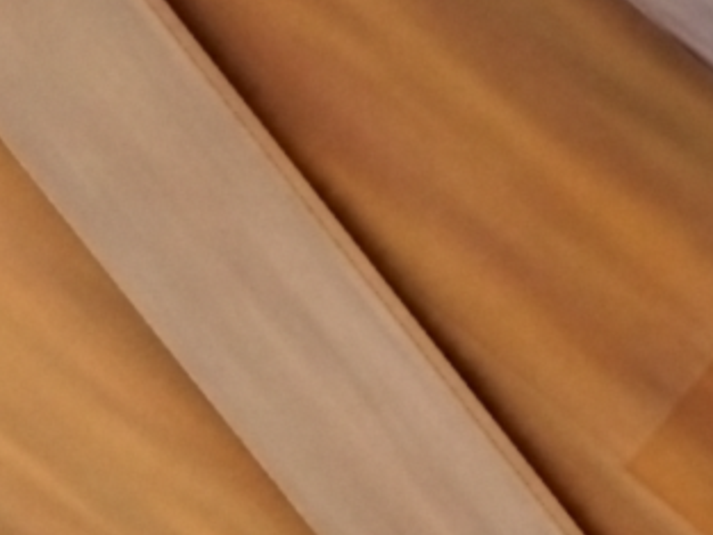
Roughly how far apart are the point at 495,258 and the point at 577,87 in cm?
1.1

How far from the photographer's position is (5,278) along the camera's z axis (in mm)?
77

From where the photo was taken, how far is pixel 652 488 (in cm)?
7.4

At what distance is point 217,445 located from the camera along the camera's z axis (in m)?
0.076

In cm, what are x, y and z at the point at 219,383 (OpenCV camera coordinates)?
(-0.7, 0.6, 6.5)

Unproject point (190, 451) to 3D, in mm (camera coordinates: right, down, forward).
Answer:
(-10, 11, 76)

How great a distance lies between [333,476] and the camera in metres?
0.065

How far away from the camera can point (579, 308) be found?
74 mm

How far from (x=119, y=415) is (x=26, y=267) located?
0.033 ft

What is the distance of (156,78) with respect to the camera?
6.5 cm

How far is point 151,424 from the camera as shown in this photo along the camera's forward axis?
7.6 cm

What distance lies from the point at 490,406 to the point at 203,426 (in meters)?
0.017

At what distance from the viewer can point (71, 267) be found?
0.076 m
